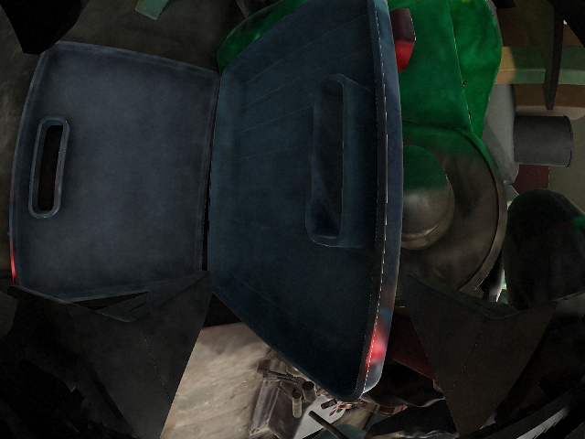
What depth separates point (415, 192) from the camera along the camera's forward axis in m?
0.19

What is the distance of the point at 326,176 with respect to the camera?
170 mm

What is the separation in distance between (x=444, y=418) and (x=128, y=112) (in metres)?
0.53

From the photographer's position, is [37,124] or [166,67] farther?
[166,67]

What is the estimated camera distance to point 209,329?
27.9 centimetres

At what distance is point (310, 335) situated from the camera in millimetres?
198

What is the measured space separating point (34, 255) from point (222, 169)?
262 mm

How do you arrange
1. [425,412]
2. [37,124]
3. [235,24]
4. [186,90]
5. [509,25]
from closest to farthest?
[37,124] → [425,412] → [186,90] → [235,24] → [509,25]

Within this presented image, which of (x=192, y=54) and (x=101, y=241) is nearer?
(x=101, y=241)

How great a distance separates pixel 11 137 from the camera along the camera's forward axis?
16.3cm

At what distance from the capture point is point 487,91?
0.968 ft

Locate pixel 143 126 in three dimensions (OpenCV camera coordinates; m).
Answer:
(-0.189, -0.117, 0.278)

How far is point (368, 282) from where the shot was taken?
16.0cm

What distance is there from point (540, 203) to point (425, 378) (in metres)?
0.23

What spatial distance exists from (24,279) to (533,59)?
0.80m

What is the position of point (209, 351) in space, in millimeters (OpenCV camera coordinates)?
(-101, 161, 279)

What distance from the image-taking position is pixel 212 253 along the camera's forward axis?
1.036ft

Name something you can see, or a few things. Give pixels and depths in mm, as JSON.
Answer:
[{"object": "blue tool case", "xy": [303, 101], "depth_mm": 215}]
